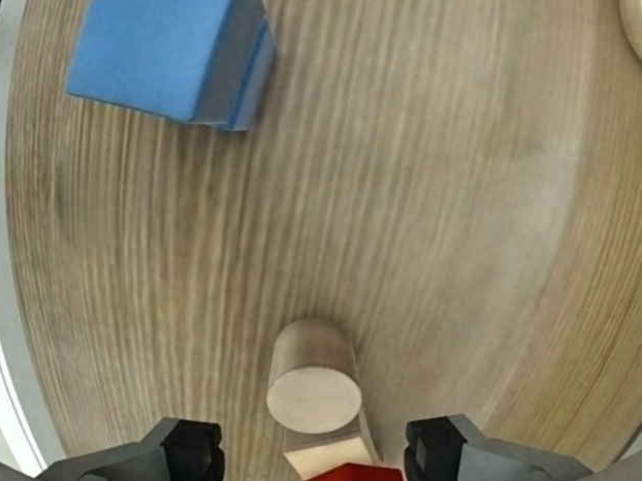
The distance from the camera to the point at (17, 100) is 94 millimetres.
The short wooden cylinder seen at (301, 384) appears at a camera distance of 97 millimetres.
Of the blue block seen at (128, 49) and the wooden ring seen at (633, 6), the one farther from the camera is the wooden ring.
